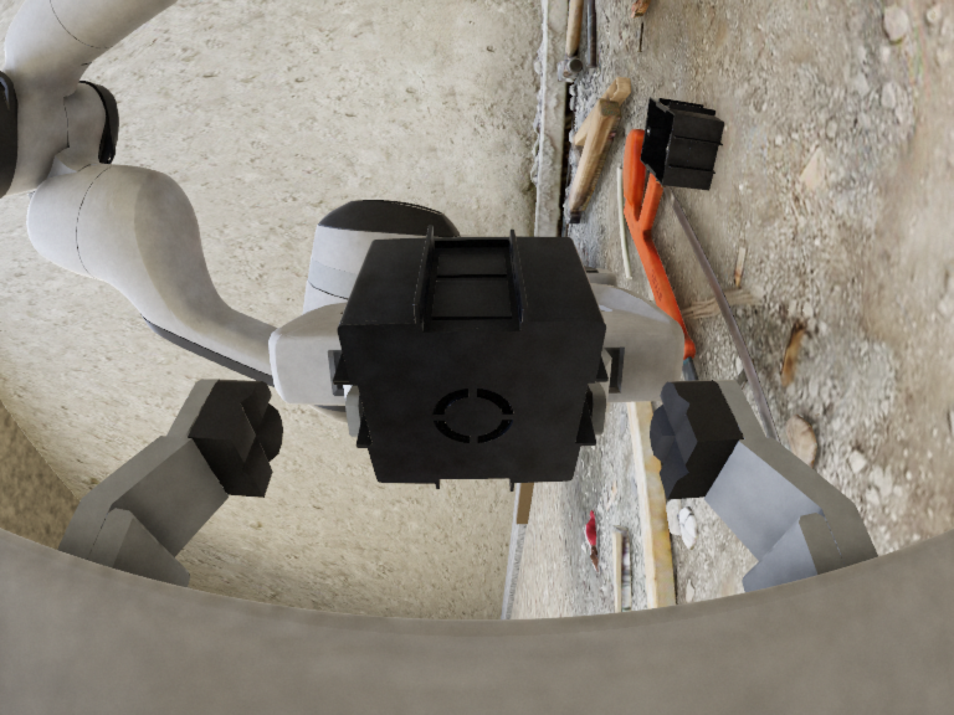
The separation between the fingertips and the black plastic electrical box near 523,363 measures 2.9 cm.
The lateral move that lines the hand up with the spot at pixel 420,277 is 1.1 cm to the left.
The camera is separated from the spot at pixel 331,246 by 31.6 cm.
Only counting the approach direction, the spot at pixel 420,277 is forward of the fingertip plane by 3.5 cm.
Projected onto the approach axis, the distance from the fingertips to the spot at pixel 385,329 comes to 2.3 cm.
